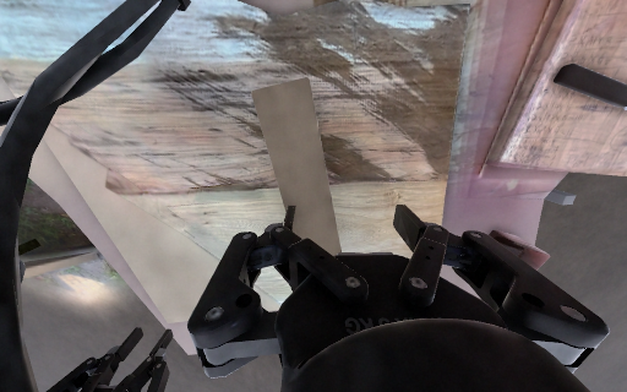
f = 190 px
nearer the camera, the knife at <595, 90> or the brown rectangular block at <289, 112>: brown rectangular block
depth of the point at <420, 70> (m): 0.205
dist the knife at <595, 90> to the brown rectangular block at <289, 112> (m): 0.332
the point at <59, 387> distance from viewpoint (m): 0.229
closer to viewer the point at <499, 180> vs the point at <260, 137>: point at <260, 137>
